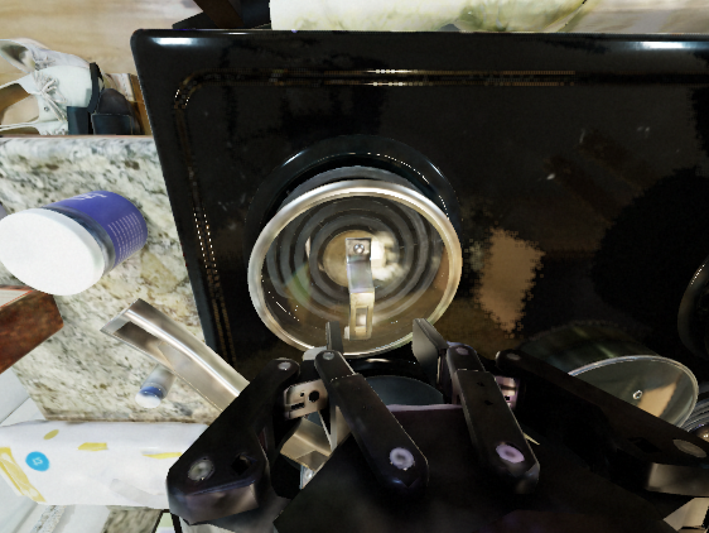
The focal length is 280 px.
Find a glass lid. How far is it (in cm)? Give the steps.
Position in the image: (334, 249)
Edges: (248, 269), (461, 269)
Size in pixels = 461 - 248 = 213 px
Physical size ≈ 17.1 cm
Depth = focal length · physical size / size in pixels = 280 · 17.1 / 213 = 22.5 cm
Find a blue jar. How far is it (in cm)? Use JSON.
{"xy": [130, 234], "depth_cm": 25.1}
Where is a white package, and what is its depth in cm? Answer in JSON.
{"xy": [70, 475], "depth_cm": 36.8}
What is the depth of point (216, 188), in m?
0.215
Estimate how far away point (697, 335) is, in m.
0.298
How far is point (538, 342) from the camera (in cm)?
29.8
